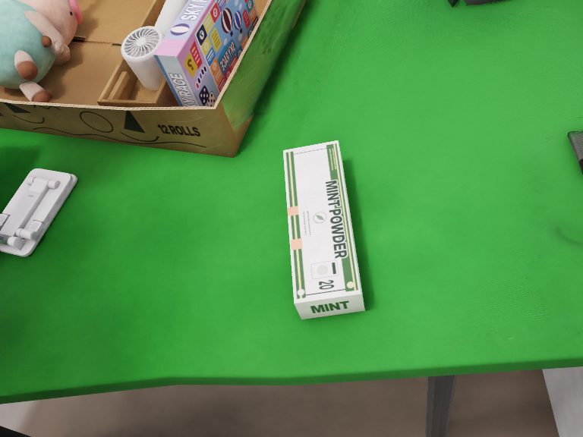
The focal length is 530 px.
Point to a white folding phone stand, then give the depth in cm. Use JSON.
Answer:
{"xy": [36, 210], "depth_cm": 62.5}

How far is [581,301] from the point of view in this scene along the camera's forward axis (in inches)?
17.87

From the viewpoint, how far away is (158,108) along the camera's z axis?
1.929ft

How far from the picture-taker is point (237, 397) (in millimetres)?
1285

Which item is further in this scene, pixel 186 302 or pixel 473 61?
pixel 473 61

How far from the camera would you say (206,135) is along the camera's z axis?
604 millimetres

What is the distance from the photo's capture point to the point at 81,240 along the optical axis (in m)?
0.602

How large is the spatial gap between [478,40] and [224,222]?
37.9 centimetres

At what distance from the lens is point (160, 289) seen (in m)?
0.545

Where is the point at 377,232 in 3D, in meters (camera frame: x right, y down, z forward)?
(0.086, 0.014, 0.531)

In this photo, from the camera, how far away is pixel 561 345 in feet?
1.437

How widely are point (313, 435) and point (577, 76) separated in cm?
93.1

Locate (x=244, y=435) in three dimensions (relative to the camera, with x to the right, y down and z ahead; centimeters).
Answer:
(-10.8, 50.1, 123.4)

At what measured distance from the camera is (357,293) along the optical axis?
18.05 inches

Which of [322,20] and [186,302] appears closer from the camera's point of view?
[186,302]

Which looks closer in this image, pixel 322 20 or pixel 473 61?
pixel 473 61

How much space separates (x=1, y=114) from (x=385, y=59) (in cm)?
50.2

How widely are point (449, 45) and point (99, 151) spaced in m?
0.456
